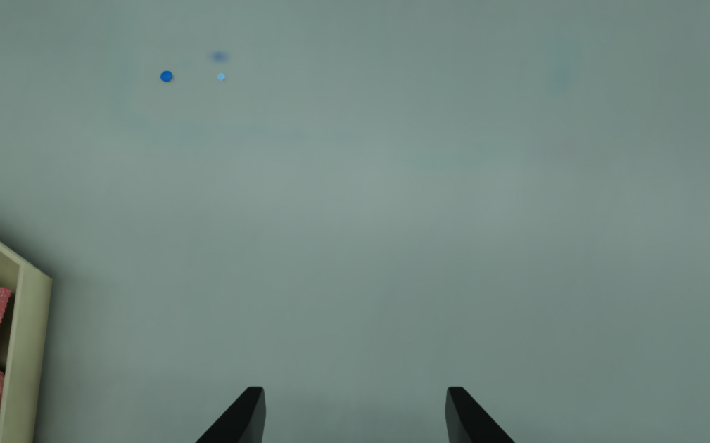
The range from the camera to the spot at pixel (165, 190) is 253 mm.
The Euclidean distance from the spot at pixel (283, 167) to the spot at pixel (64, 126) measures 147 mm.
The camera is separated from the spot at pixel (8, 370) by 210 mm.
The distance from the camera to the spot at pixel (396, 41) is 250 mm.
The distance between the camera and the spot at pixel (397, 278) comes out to 231 mm.
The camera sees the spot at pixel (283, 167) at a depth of 247 mm.
